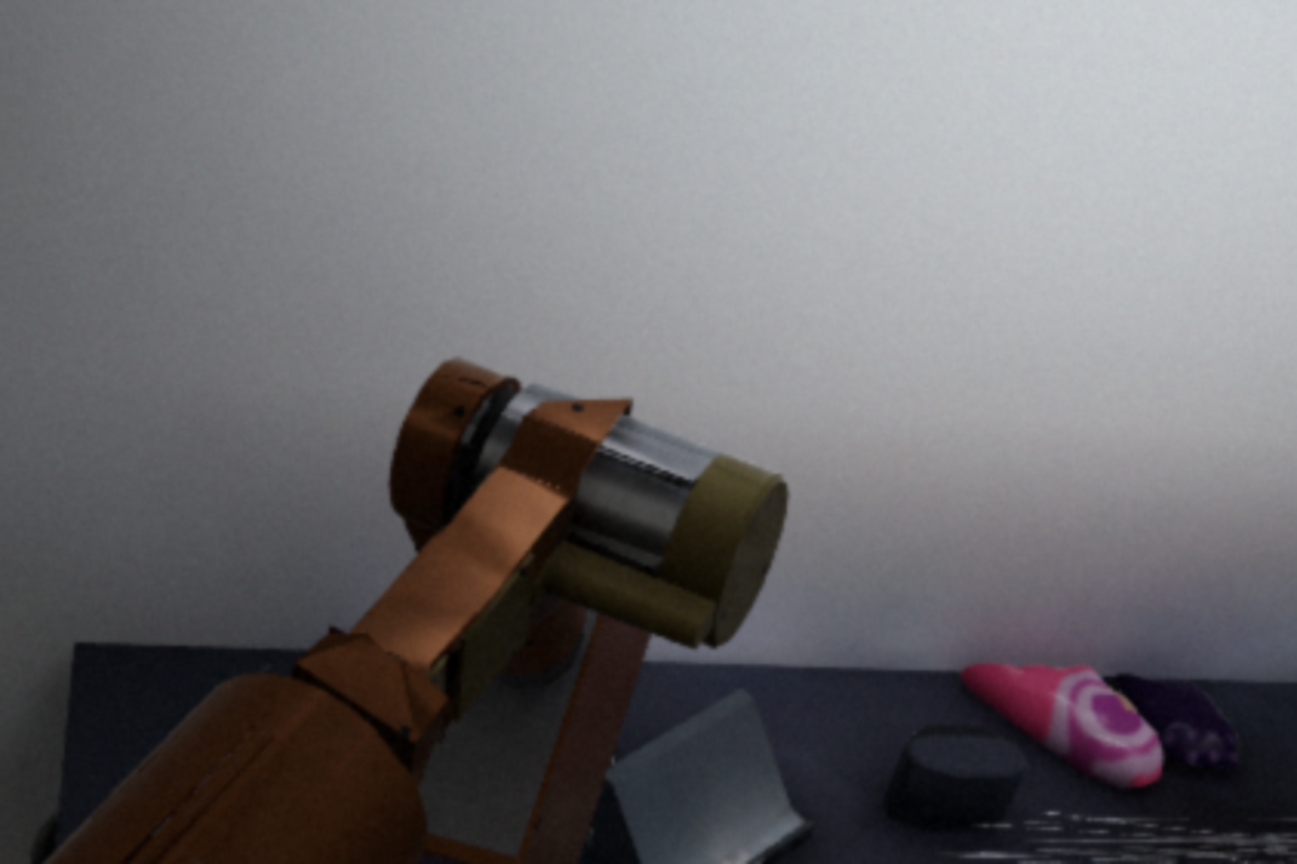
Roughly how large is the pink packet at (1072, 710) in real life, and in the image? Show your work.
Real size ≈ 9.0 cm
Edges: (1005, 664), (1161, 772)
Apparent size = √((1161 - 1005)² + (772 - 664)²) = 190 px
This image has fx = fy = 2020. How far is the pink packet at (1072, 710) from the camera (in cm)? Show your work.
Distance from the camera = focal length × real size / apparent size = 2020 × 9.0 / 190 = 95.7 cm
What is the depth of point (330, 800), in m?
0.41
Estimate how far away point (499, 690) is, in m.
0.66
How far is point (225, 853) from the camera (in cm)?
39.6
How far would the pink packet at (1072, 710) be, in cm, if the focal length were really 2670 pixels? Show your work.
Distance from the camera = focal length × real size / apparent size = 2670 × 9.0 / 190 = 126.5 cm
